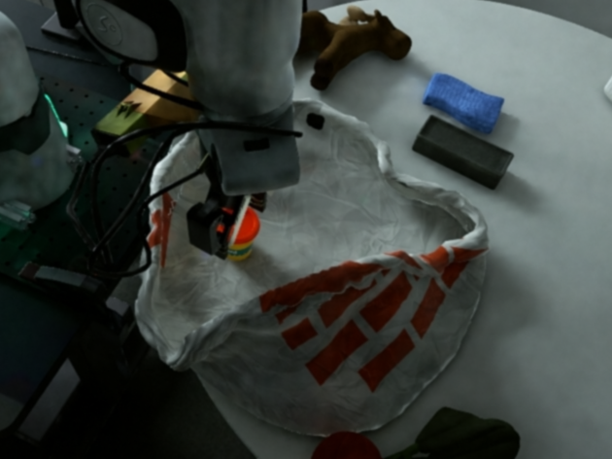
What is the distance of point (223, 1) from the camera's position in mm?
388

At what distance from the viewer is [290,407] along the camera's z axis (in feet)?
1.901

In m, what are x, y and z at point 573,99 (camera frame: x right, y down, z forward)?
(0.411, -0.199, 0.935)

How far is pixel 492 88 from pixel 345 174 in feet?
1.009

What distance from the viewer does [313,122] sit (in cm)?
49.2

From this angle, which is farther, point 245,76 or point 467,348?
point 467,348

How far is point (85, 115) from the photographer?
0.846 meters

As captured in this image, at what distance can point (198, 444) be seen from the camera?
5.315ft

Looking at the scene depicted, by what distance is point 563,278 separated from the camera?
74.6 cm

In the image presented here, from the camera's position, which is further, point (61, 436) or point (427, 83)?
point (61, 436)

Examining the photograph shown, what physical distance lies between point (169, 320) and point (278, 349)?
12.1 centimetres

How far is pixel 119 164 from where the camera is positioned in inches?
31.64

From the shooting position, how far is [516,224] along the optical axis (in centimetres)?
78.6

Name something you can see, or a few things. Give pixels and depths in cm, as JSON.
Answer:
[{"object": "dark rectangular block", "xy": [468, 153], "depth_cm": 80.5}, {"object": "brown plush toy", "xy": [391, 39], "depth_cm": 91.1}]

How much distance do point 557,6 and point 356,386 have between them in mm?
1059

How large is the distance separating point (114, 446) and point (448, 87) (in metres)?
1.282

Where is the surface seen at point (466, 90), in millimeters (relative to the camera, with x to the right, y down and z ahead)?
(236, -204, 890)

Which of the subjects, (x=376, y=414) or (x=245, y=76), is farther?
(x=376, y=414)
